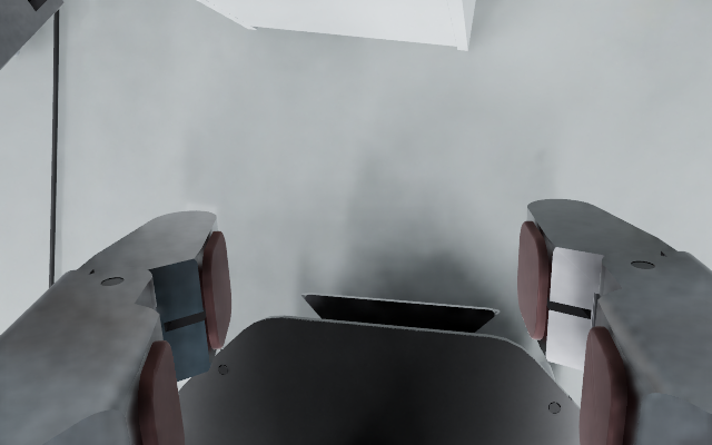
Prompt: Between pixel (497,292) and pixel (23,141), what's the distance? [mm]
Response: around 831 mm

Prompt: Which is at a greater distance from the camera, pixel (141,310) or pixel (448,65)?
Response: pixel (448,65)

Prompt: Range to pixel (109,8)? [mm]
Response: around 969 mm

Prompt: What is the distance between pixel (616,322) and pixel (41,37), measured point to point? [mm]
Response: around 1108 mm

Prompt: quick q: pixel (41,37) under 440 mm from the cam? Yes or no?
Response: no

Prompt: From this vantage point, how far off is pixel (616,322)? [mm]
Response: around 111 mm

